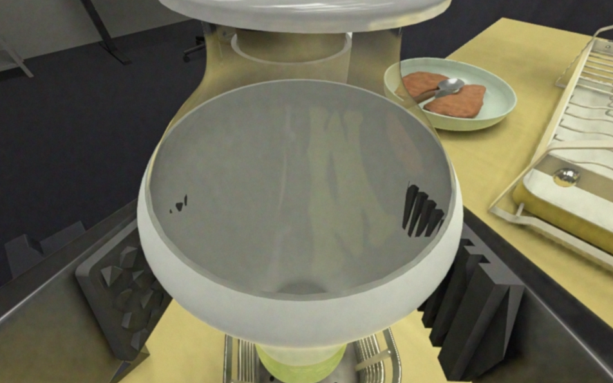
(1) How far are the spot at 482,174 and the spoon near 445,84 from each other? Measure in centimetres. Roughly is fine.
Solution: 20 centimetres
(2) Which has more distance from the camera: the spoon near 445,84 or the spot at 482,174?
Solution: The spoon near 445,84
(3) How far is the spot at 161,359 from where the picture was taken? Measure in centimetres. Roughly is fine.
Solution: 19 centimetres
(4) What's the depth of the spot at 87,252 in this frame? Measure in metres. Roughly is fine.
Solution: 0.04 metres
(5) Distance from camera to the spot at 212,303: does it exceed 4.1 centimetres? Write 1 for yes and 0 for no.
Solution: 0
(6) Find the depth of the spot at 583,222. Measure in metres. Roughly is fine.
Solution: 0.24 metres
